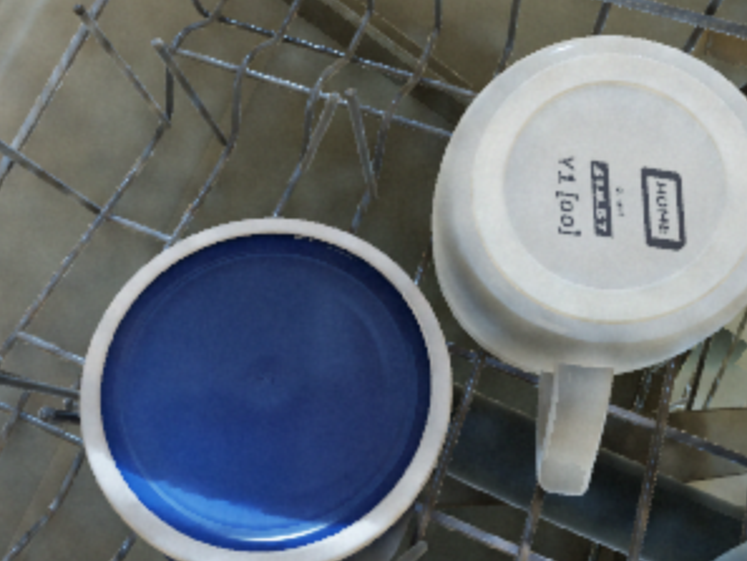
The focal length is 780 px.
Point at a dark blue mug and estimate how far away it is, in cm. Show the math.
Position in the image: (293, 350)
Edges: (81, 422), (399, 543)
Apparent span = √((399 − 81)² + (543 − 422)²) = 340 px
Actual span ≈ 8.4 cm
Distance from the camera = focal length × actual span / apparent span = 780 × 8.4 / 340 = 19.3 cm
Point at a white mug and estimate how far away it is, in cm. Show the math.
Position in the image: (599, 275)
Edges: (484, 347), (720, 75)
Apparent span = √((720 − 484)² + (347 − 75)²) = 360 px
Actual span ≈ 9.7 cm
Distance from the camera = focal length × actual span / apparent span = 780 × 9.7 / 360 = 21.0 cm
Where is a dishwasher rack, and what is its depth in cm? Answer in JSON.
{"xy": [675, 514], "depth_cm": 28.6}
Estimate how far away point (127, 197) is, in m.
0.408
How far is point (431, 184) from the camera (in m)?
0.520
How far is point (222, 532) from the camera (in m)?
0.159
